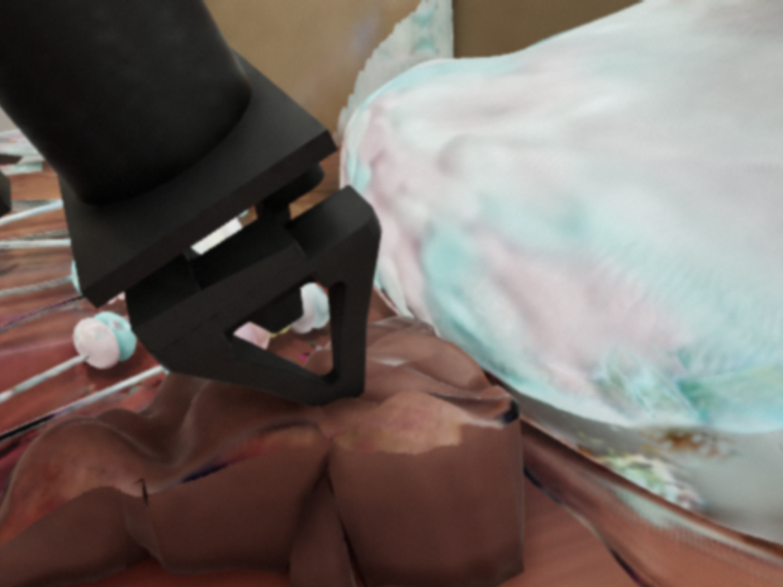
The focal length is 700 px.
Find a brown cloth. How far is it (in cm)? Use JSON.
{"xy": [194, 492], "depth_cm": 22.7}
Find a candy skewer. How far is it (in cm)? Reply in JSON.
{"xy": [94, 342], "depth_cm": 33.3}
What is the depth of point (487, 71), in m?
0.369
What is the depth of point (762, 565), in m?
0.258
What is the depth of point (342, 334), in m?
0.209
